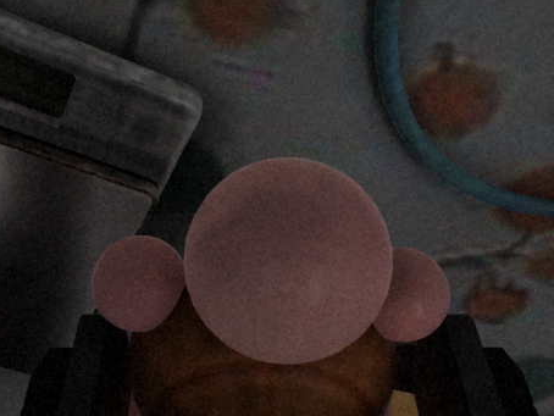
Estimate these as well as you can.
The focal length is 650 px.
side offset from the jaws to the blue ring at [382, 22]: 2.6 cm right
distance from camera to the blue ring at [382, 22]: 14.7 cm
